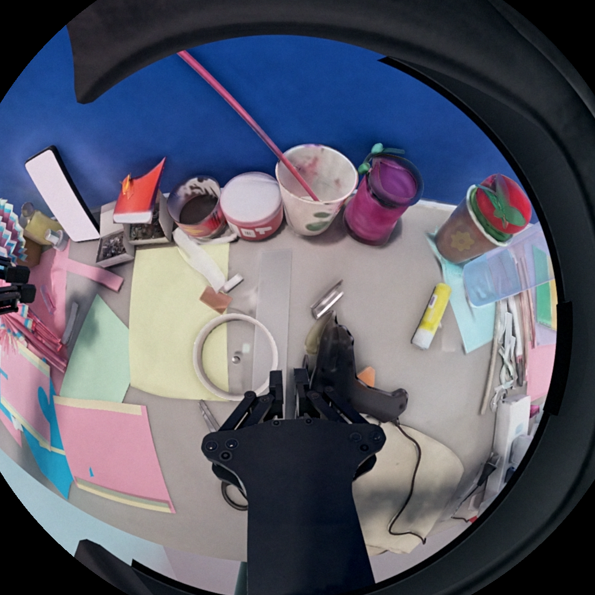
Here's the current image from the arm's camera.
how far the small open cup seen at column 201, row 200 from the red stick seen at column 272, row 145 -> It's about 13.0 centimeters.
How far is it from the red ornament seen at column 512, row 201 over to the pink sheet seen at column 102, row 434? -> The distance is about 52.8 centimeters.
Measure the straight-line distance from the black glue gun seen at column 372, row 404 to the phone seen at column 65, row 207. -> ~43.9 centimeters
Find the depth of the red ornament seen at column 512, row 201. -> The depth is 15.0 centimeters.
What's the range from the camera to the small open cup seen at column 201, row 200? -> It's about 26.3 centimeters away.
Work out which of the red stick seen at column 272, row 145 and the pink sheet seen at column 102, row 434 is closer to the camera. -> The red stick is closer.
